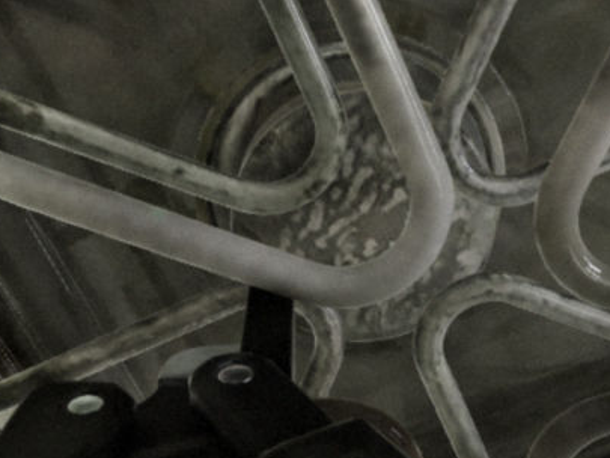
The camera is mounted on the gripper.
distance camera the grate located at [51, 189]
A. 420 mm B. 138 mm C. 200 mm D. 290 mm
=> B. 138 mm
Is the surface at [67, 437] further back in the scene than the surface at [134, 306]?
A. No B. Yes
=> A. No
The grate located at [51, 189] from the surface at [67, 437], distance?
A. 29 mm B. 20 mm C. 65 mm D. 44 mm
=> D. 44 mm
